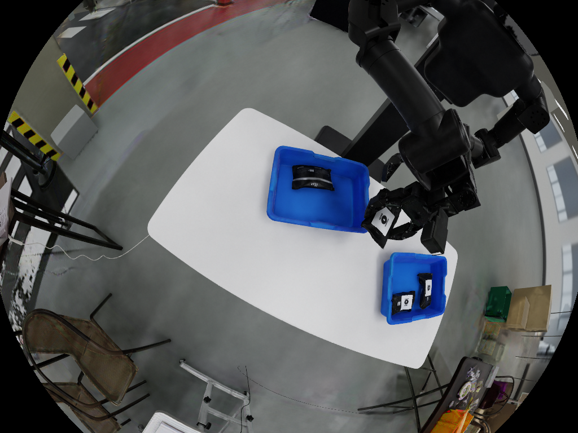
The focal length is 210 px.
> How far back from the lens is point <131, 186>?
123.2 cm or so.
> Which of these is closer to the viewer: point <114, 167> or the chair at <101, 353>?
The chair at <101, 353> is closer to the camera.
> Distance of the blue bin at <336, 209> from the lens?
It's about 67.1 cm away.
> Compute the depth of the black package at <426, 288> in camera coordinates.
Its depth is about 62.7 cm.
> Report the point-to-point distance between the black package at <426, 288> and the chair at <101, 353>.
About 158.3 cm.
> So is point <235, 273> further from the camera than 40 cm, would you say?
yes
